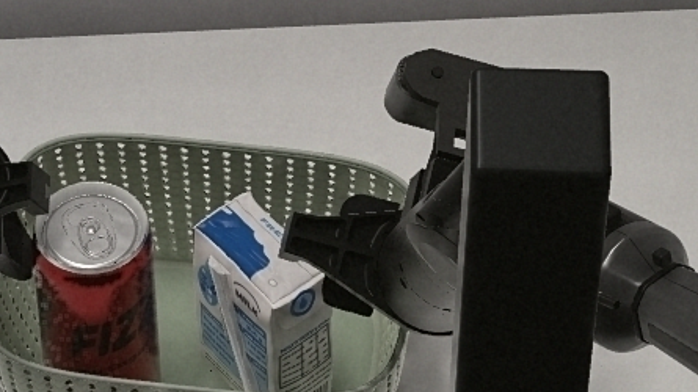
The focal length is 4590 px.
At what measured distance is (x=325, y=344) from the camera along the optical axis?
7.405 ft

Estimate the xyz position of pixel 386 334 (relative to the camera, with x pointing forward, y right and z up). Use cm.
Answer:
(230.7, 1.9, -7.0)

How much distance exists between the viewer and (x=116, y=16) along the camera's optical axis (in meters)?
2.48

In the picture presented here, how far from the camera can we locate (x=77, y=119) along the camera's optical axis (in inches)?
95.16

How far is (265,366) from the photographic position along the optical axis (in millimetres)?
2244

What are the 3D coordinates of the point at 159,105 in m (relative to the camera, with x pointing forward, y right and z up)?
(2.423, -0.100, 0.048)

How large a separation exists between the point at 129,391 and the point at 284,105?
0.896 feet

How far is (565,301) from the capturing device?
1335mm

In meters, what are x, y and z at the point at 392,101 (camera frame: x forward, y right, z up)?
(2.130, 0.020, 0.044)

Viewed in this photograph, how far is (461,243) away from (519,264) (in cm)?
2.9

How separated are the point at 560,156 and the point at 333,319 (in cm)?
104.1

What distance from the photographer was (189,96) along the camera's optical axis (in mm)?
2427

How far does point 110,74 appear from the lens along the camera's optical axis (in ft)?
7.99

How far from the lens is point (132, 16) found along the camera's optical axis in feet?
8.14

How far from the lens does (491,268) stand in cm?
132.3
